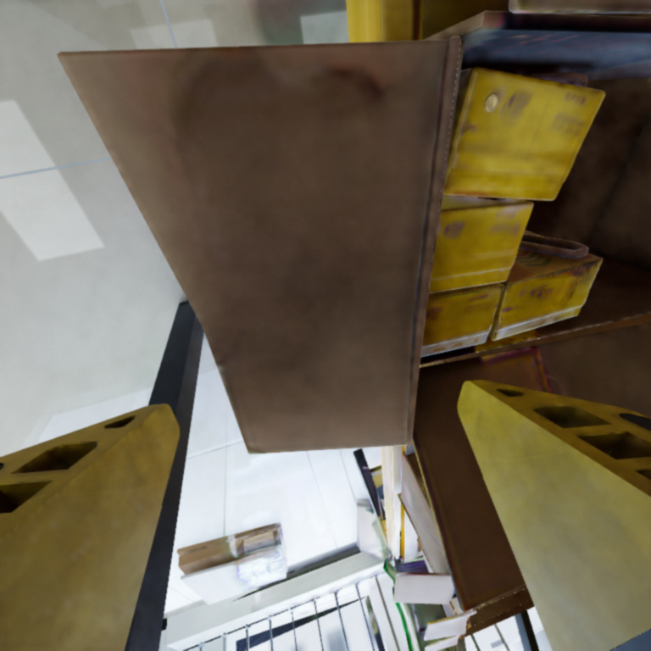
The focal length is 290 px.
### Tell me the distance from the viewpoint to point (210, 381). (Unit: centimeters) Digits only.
76.6

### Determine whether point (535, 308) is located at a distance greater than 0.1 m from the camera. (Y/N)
Y.

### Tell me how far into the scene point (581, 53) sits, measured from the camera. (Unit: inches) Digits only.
3.9

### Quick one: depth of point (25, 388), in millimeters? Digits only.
648

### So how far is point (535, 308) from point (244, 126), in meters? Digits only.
0.183

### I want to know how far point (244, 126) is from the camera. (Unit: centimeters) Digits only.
6.8

